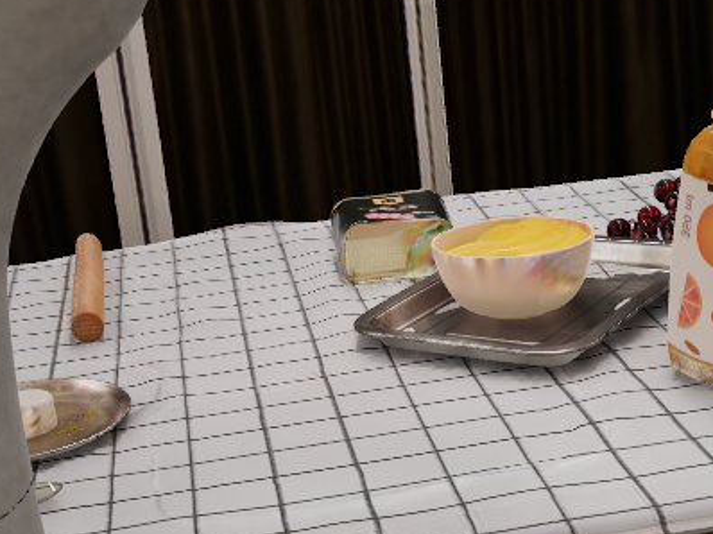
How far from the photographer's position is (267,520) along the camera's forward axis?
2.671 feet

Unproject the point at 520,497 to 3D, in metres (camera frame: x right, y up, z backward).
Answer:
(0.088, -0.123, -0.803)

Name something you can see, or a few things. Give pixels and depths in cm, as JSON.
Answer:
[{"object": "fruit drink bottle", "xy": [710, 339], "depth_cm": 91.8}, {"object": "brown wooden rolling pin", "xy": [90, 267], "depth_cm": 125.0}, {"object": "silver rectangular tray", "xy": [590, 301], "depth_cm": 110.4}]

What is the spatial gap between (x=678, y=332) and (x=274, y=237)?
0.51 meters

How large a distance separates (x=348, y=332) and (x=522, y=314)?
0.13m

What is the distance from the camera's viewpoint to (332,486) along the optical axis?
33.40 inches

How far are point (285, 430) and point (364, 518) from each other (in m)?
0.14

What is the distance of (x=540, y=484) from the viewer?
81.6 cm

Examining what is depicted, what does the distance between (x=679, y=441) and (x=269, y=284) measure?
0.47m

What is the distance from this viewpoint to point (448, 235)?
112.3cm

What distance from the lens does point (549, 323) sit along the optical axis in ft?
3.50

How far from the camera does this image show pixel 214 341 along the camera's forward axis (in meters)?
1.11

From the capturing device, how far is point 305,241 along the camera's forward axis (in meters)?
1.34

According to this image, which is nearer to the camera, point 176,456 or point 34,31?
point 34,31

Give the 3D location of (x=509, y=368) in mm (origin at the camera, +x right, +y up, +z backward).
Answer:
(101, -67, -999)

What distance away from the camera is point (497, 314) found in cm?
106.5
